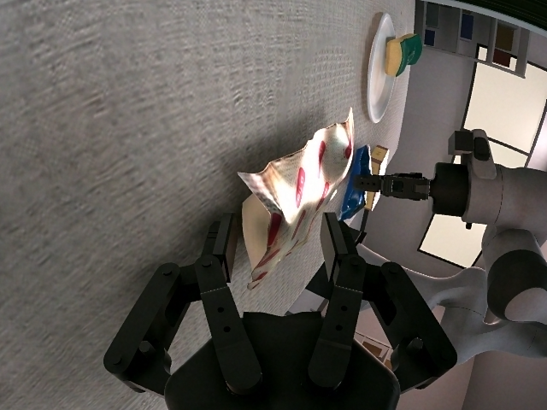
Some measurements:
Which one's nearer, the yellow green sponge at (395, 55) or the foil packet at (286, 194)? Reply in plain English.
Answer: The foil packet is in front.
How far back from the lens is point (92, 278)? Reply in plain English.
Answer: Depth: 9.8 cm.
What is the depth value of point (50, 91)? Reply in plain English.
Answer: 6.2 cm, roughly.
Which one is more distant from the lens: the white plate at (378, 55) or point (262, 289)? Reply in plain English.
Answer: The white plate at (378, 55) lies farther out.
